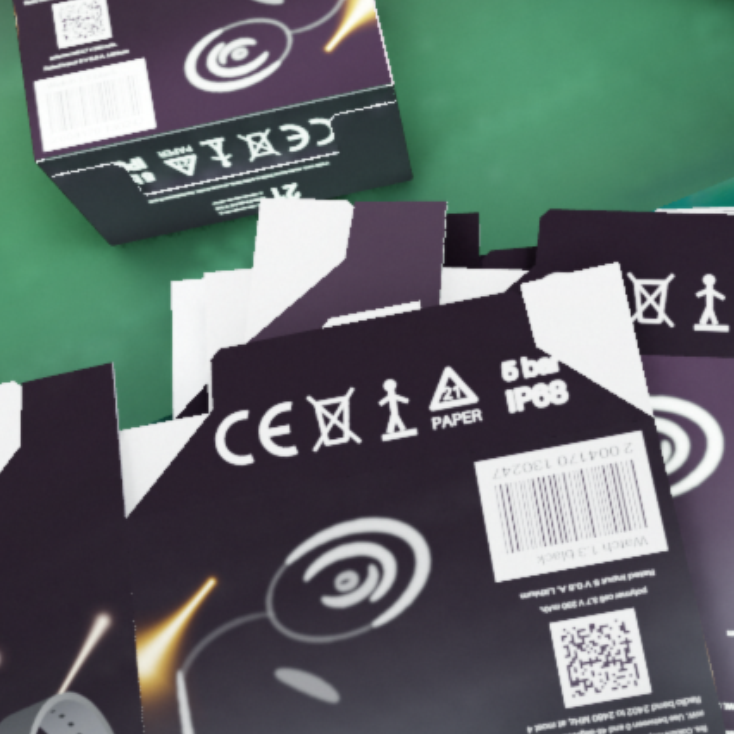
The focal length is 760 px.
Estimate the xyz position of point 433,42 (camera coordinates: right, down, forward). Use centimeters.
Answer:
(2.7, -10.3, 29.7)

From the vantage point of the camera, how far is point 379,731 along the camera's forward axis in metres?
0.122

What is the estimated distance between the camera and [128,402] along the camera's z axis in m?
0.261

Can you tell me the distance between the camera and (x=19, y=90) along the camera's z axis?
318 millimetres

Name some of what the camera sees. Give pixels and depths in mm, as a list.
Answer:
- dark purple box [262, 9]: 258 mm

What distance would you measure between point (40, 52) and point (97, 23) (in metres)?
0.018

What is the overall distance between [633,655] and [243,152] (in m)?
0.192

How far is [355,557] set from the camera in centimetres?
13.6

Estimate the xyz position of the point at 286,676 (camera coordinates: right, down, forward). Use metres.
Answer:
(-0.014, 0.055, 0.130)

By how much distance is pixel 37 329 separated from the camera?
277 mm

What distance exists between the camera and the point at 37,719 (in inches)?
5.43

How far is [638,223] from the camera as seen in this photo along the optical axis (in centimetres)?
15.8

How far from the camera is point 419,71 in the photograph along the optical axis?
293 millimetres
